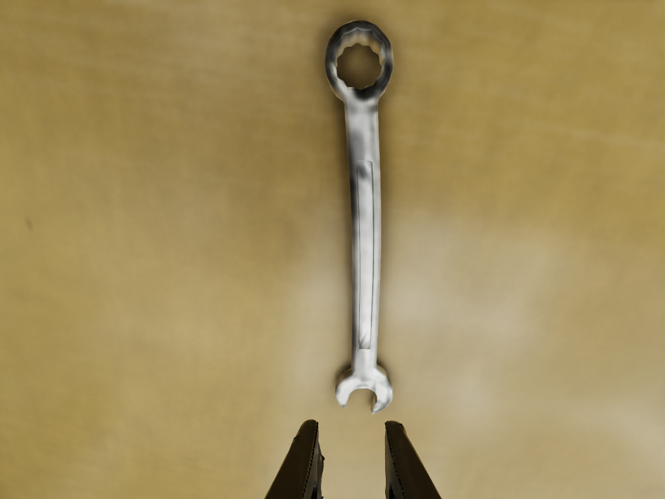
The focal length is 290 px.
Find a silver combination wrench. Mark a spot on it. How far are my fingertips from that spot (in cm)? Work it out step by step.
Where the fingertips would meet: at (351, 434), depth ≈ 9.0 cm
Silver combination wrench: at (366, 340), depth ≈ 13.9 cm
Ahead = object depth - fingertip depth = 13.9 - 9.0 = 4.9 cm
Right of the fingertips ≈ 1.0 cm
Down from the fingertips ≈ -1.5 cm
Straight-line distance = sqrt(ahead^2 + right^2 + down^2) = sqrt(4.9^2 + 1.0^2 + (-1.5)^2) = 5.2 cm
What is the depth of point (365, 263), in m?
0.122
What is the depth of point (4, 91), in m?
0.113
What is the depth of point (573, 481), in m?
0.180
